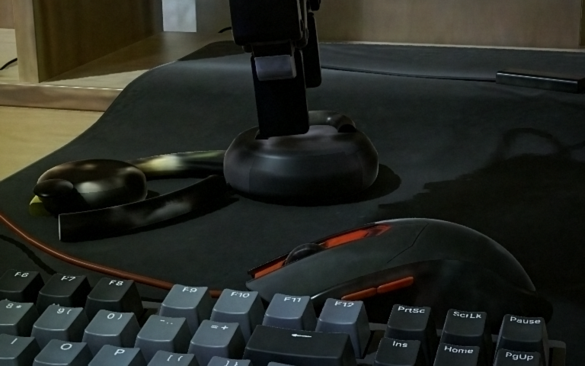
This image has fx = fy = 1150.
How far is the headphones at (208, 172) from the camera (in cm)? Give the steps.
Actual size ≈ 19.0 cm
Opposite edges: (32, 199), (374, 147)
Apparent size = √((374 − 32)² + (199 − 147)²) = 346 px
Depth = focal length × actual size ÷ apparent size = 1150 × 19.0 ÷ 346 = 63.2 cm
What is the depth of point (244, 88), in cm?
82.5
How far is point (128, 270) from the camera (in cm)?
54.1
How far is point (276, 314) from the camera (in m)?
0.397
